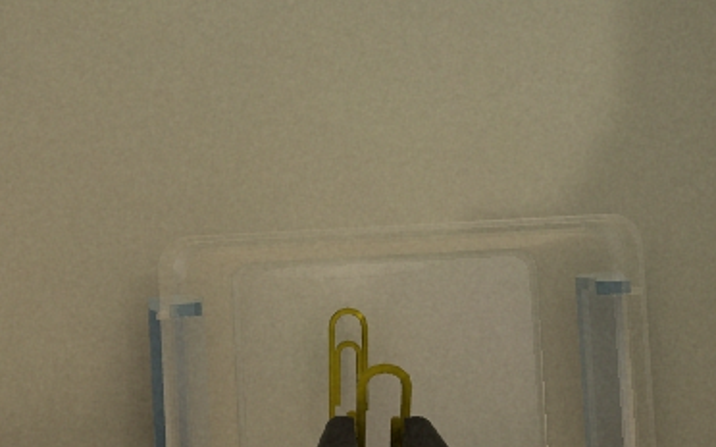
the yellow clip at pixel (x=370, y=372) camera range (inches) = 3.8
point (x=332, y=353) depth (from camera) (inches) = 6.4
point (x=345, y=345)-point (x=422, y=434) closer to camera = point (x=422, y=434)
viewer distance to point (x=341, y=438) (inches) = 3.7
point (x=191, y=305) depth from viewpoint (inches) = 5.1
point (x=339, y=372) observed depth (inches) = 6.4
